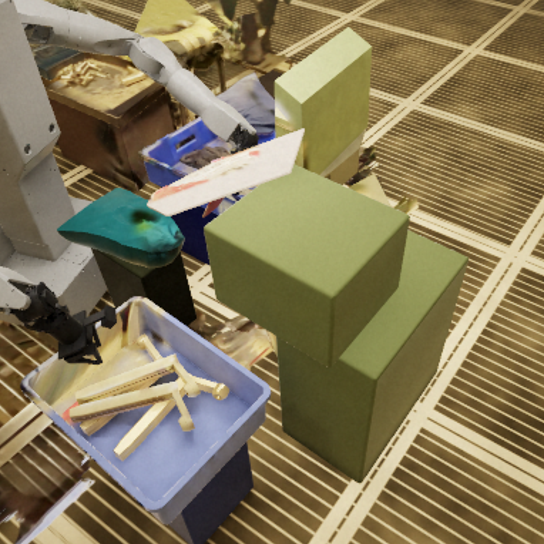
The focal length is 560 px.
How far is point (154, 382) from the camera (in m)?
1.50
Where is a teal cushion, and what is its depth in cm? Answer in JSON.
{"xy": [108, 220], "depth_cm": 171.9}
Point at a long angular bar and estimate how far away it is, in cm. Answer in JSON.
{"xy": [127, 442], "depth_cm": 134.4}
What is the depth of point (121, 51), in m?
1.90
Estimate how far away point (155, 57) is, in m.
1.89
